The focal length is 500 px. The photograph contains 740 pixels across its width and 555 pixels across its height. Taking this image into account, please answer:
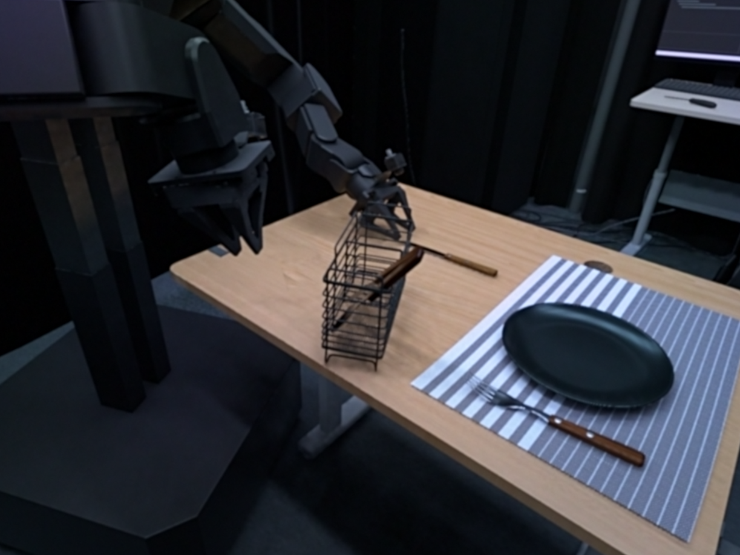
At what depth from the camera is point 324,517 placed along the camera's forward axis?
1146mm

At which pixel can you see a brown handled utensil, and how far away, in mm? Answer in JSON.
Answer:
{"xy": [388, 284], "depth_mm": 551}

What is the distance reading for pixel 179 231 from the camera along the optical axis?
201.4cm

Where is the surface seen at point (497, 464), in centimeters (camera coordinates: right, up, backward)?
(13.3, -19.5, -51.8)

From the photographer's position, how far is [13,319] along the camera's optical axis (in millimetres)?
1553

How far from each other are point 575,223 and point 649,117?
0.579 m

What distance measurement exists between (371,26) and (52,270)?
1.469 meters

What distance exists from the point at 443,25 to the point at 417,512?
187.0cm

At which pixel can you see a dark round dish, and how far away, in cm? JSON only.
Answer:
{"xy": [543, 331], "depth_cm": 70.1}

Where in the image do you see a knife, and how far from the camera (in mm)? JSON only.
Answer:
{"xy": [489, 273], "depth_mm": 841}

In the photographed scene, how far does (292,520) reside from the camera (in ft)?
3.729

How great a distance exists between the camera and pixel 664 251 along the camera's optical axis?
2.362m

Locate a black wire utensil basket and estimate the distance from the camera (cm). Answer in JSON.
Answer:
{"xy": [392, 308], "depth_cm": 64.6}

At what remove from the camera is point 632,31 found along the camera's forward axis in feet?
7.242

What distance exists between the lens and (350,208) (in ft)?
3.505

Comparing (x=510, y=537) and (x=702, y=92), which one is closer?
(x=510, y=537)

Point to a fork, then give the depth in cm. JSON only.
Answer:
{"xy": [589, 438], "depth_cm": 53.8}

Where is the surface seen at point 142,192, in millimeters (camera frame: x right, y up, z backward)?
(-840, 313, -1821)

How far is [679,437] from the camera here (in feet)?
1.825

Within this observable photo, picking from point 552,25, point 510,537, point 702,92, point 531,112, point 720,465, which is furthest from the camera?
point 531,112

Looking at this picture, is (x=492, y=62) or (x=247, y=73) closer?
(x=247, y=73)

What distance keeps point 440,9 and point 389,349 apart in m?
1.874
